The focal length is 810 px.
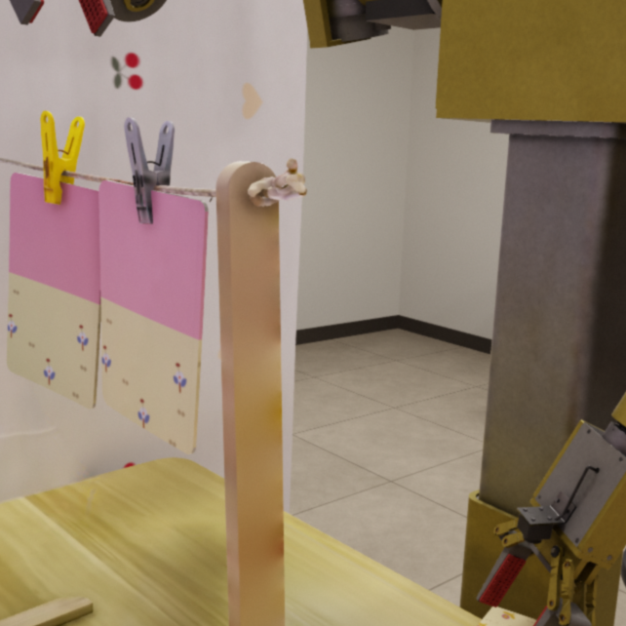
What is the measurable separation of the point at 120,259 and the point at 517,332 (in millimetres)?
521

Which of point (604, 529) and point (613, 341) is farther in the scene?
point (613, 341)

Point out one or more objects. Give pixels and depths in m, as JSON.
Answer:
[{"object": "wooden drying rack", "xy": [253, 230], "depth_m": 0.369}, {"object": "grey clip", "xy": [146, 176], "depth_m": 0.430}, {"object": "yellow clothes clip", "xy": [69, 160], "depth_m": 0.511}]

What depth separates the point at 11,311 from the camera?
0.561 metres

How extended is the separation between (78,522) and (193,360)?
2.235ft

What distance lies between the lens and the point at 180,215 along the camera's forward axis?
41.7 cm

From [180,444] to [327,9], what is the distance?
79.6 centimetres

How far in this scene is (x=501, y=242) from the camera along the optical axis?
2.856 ft

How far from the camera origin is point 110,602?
851 mm

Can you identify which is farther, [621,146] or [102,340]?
[621,146]

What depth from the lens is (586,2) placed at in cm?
73.9

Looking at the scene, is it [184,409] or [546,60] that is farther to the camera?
[546,60]

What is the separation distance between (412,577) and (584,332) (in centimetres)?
167.3

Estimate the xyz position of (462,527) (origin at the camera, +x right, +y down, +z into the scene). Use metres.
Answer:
(0.491, 0.701, 2.614)

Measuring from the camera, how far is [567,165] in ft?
2.603

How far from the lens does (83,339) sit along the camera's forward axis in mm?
513

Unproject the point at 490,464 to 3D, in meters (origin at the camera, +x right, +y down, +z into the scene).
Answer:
(0.204, 0.174, 0.914)

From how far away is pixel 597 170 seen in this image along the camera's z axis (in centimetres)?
77.1
